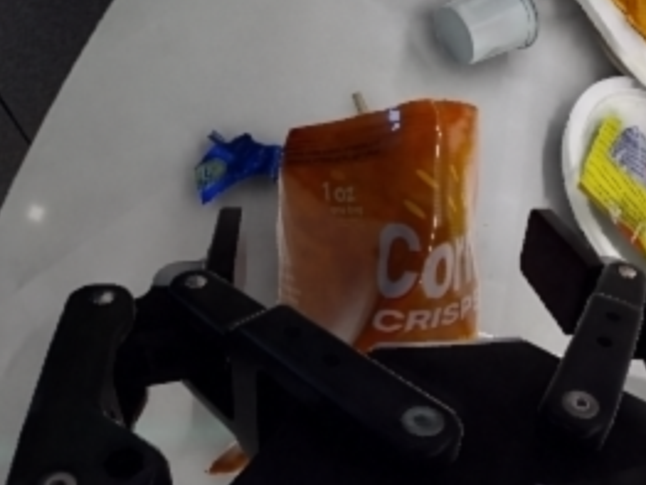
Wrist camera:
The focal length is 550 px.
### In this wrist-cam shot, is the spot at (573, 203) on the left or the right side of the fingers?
right

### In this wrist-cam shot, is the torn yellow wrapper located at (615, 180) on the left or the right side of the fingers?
right

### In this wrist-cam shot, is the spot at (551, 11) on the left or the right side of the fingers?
right

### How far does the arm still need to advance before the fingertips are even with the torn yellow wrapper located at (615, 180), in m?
0.11m

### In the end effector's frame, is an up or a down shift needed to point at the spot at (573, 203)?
down

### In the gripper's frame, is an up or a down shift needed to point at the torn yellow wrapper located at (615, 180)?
down

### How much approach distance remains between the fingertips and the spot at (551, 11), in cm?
21cm

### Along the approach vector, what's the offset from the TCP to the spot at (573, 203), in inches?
4in

